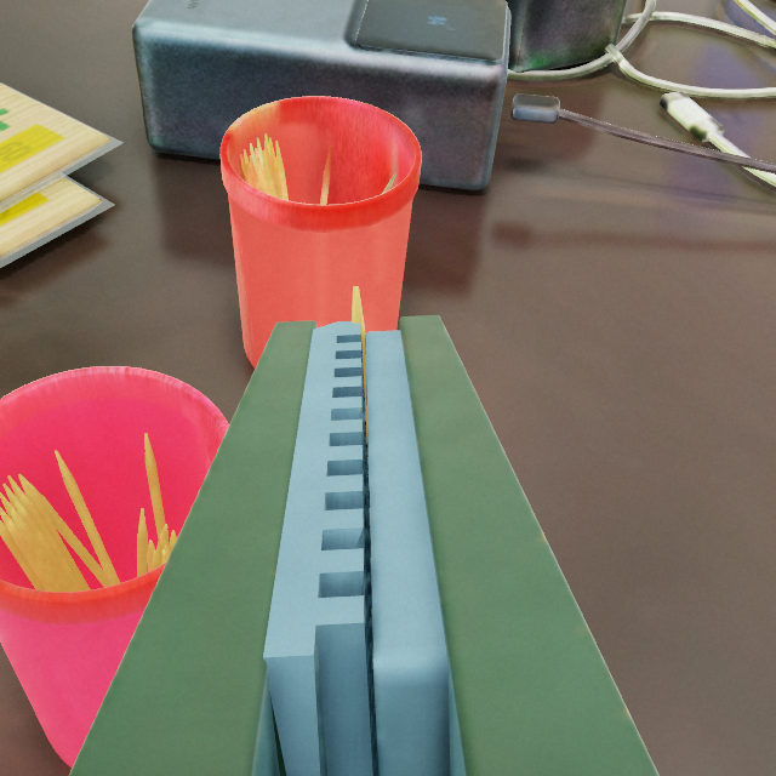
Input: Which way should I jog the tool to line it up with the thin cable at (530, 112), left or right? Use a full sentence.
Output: The lateral correction needed for the thin cable at (530, 112) is to the right.
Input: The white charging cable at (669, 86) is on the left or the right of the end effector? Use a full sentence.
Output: Horizontally, the white charging cable at (669, 86) is offset from the gripper to the right.
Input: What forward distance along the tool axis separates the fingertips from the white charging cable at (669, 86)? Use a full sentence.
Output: In the gripper's forward direction, the gap from the tips to the white charging cable at (669, 86) measures 13 inches.
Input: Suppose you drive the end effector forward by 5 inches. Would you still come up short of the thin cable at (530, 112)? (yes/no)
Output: yes
